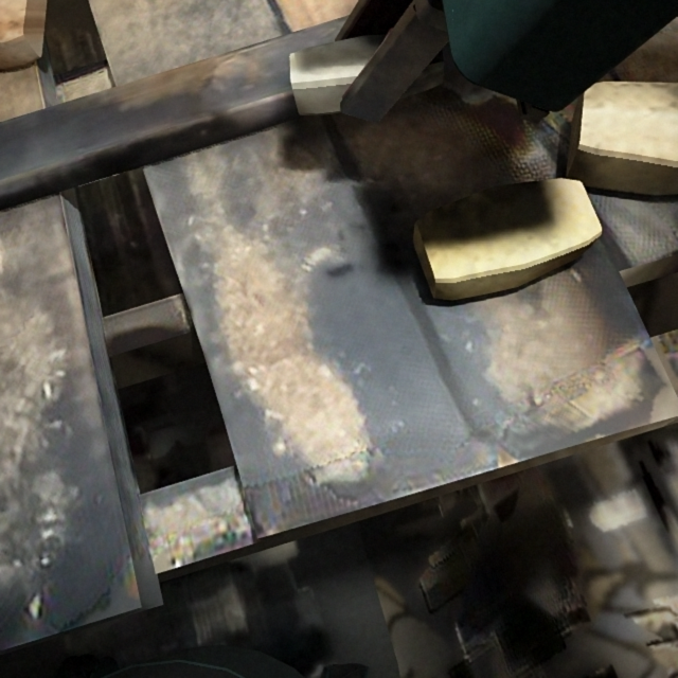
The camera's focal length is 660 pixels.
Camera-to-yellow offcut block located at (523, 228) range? about 27.5 cm
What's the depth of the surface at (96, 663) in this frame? about 101.3 cm
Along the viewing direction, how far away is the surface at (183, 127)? about 31.9 cm
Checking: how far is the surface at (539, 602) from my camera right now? about 86.6 cm
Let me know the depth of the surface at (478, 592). about 96.4 cm
